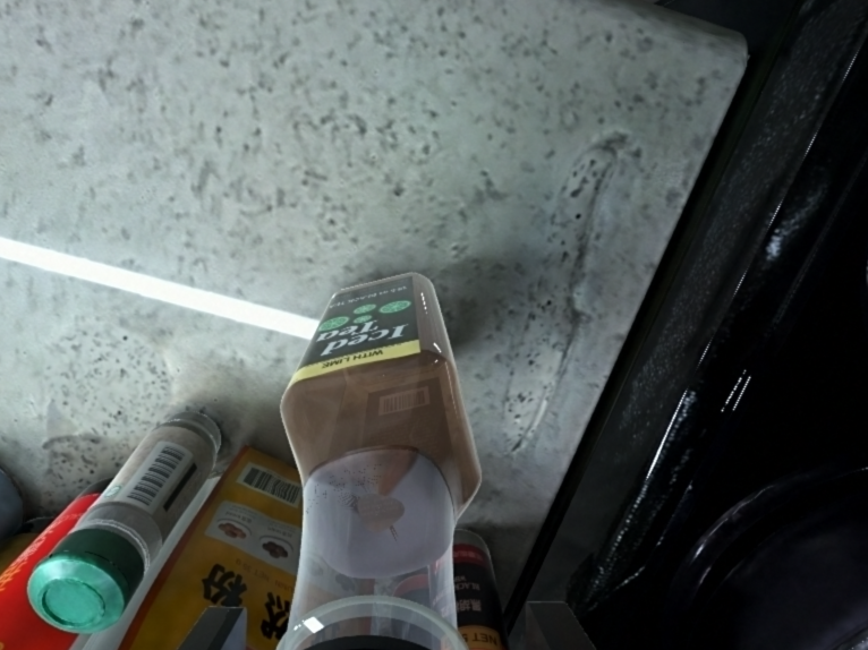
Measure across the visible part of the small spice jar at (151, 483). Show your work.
Actual size ≈ 4.0 cm
Edges: (123, 465), (186, 507)
Size in the image = √((186 − 123)² + (507 − 465)²) = 76 px
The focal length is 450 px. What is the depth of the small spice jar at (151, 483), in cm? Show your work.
Distance from the camera = focal length × actual size ÷ size in the image = 450 × 4.0 ÷ 76 = 23.7 cm
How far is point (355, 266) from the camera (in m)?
0.27
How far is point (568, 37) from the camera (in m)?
0.23
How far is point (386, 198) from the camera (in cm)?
25.7
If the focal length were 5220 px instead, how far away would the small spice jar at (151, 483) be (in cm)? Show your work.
Distance from the camera = focal length × actual size ÷ size in the image = 5220 × 4.0 ÷ 76 = 274.7 cm
